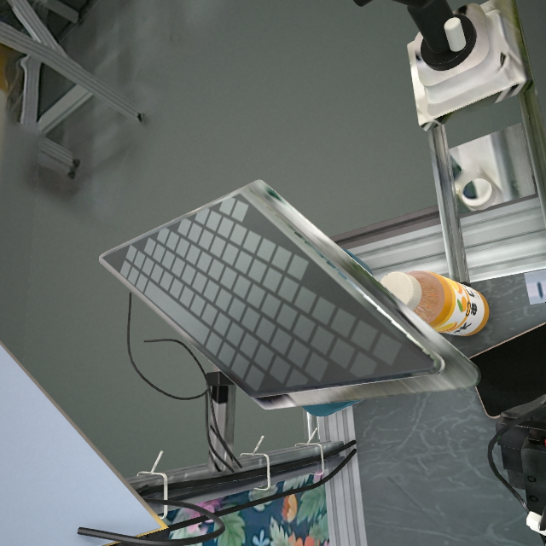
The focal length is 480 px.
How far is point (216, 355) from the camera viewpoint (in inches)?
15.91

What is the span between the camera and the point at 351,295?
0.327 meters

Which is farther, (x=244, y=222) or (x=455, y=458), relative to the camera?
(x=455, y=458)

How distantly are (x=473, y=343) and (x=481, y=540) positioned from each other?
0.768 ft

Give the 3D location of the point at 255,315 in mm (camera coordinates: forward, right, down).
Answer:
(382, -14, 34)

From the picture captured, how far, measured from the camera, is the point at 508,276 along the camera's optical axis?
1.955ft

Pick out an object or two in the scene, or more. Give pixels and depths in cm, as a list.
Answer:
- black cables (159, 542): 23.8 cm
- keyboard (316, 339): 34.0 cm

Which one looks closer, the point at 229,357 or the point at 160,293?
the point at 229,357

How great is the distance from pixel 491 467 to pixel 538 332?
32.0cm

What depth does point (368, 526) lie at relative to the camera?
666mm

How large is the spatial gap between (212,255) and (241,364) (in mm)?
104

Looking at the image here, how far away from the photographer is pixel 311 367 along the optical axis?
339mm

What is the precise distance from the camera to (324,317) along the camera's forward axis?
338 millimetres

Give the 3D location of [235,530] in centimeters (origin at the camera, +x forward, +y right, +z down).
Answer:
(57.2, -4.6, 30.9)

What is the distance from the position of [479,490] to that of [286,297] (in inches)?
16.04

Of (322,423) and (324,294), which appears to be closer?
(324,294)

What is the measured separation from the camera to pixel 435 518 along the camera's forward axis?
60.9 cm

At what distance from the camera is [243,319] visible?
0.390 metres
